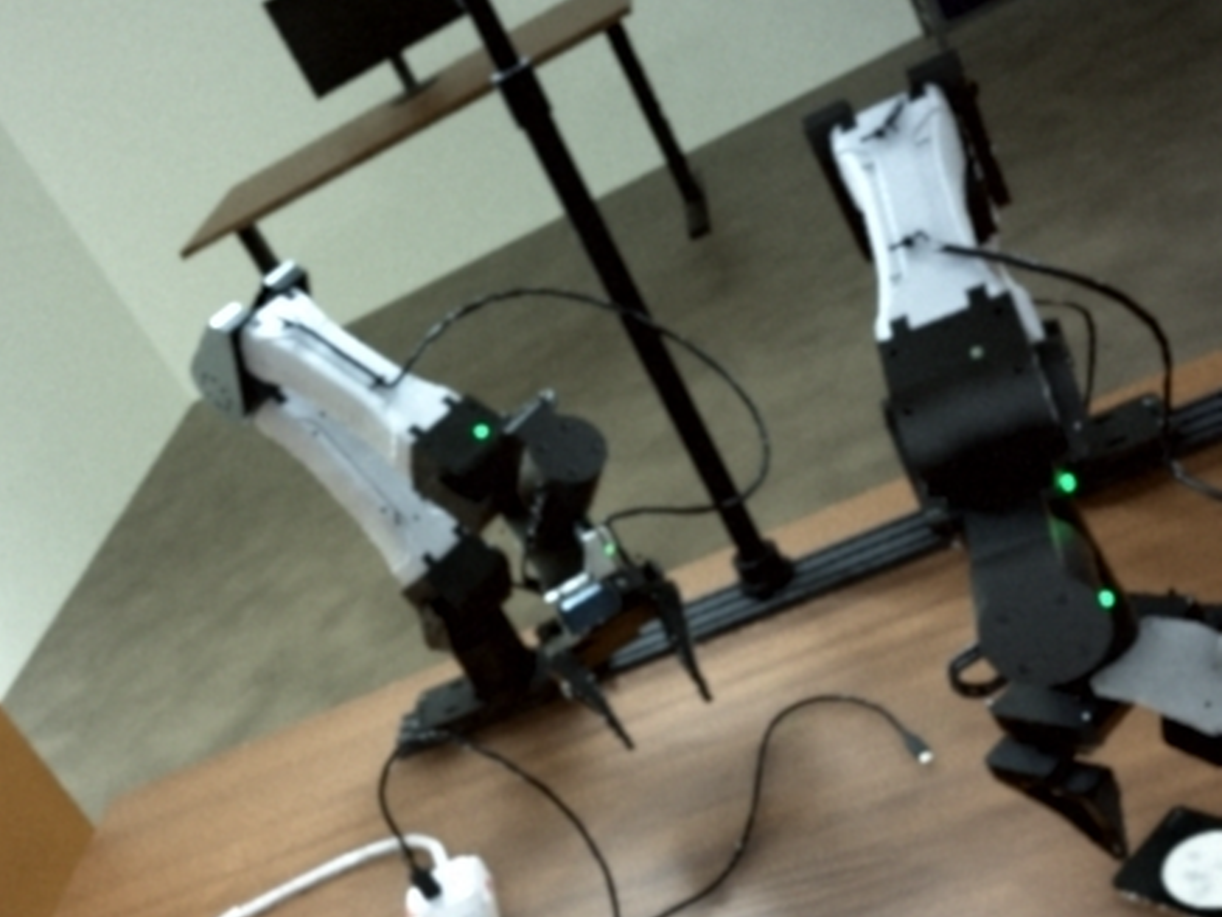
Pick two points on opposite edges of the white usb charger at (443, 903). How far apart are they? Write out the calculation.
Physical size ≈ 5.6 cm
Edges: (418, 916), (487, 882)
Apparent size = √((487 − 418)² + (916 − 882)²) = 77 px
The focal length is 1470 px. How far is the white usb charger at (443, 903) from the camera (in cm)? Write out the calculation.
Depth = focal length × physical size ÷ apparent size = 1470 × 5.6 ÷ 77 = 106.9 cm
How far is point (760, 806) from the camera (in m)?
1.06
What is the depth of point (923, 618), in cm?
114.4
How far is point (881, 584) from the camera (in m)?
1.21
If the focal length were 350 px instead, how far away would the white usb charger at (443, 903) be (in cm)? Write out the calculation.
Depth = focal length × physical size ÷ apparent size = 350 × 5.6 ÷ 77 = 25.5 cm
